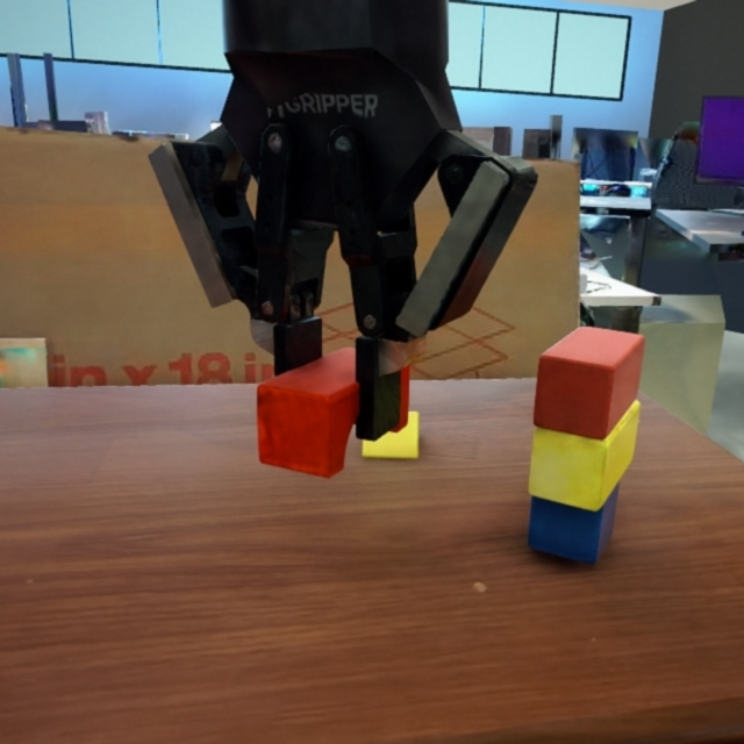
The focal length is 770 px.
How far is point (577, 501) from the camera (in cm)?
29.9
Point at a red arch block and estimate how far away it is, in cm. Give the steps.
Pixel: (300, 428)
Opposite edges: (256, 413), (358, 413)
Size in the image = 358 - 256 = 102 px
Actual size ≈ 3.5 cm
Depth = focal length · actual size / size in the image = 770 · 3.5 / 102 = 26.4 cm
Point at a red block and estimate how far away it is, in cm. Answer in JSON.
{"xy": [567, 388], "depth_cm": 28.9}
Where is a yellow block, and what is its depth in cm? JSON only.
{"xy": [600, 463], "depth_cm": 29.1}
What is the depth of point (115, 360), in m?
0.521
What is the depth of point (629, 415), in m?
0.321
